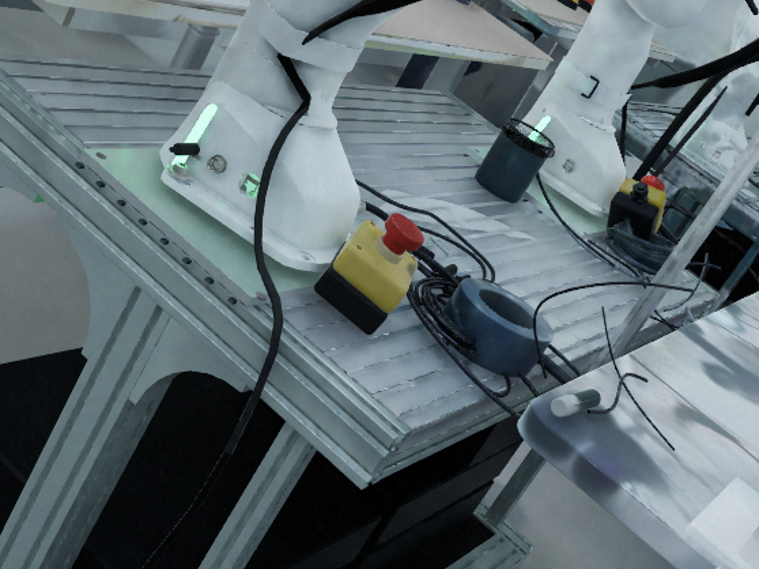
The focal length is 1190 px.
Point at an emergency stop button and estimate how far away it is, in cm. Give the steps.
Pixel: (365, 290)
Edge pixels: (338, 311), (413, 223)
Size in the image = sqrt((413 - 338)^2 + (311 - 223)^2) = 116 px
Actual size: about 10.8 cm
Depth = focal length * actual size / size in the image = 1190 * 10.8 / 116 = 110.8 cm
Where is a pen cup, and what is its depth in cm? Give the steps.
Pixel: (513, 164)
Edge pixels: (491, 146), (535, 175)
Size in the image = sqrt((535 - 491)^2 + (175 - 146)^2) = 53 px
Actual size: about 7.8 cm
Depth = focal length * actual size / size in the image = 1190 * 7.8 / 53 = 175.1 cm
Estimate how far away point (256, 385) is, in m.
1.020
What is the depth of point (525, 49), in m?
2.036
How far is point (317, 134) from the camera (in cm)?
112.5
